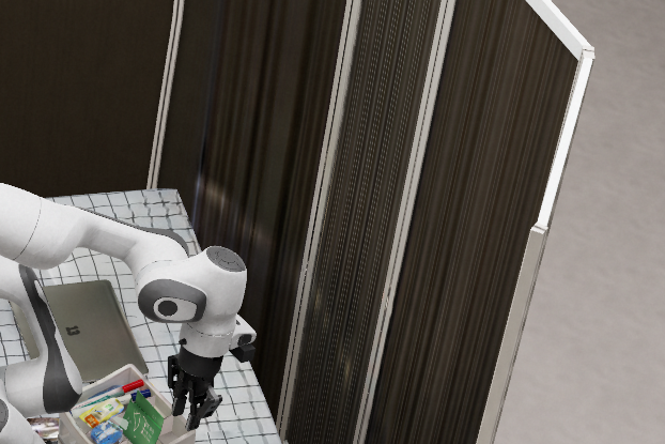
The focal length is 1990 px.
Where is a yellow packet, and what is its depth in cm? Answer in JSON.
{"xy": [102, 411], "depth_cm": 351.9}
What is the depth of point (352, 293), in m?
4.231
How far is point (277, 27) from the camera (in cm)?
419.7
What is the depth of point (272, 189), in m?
4.440
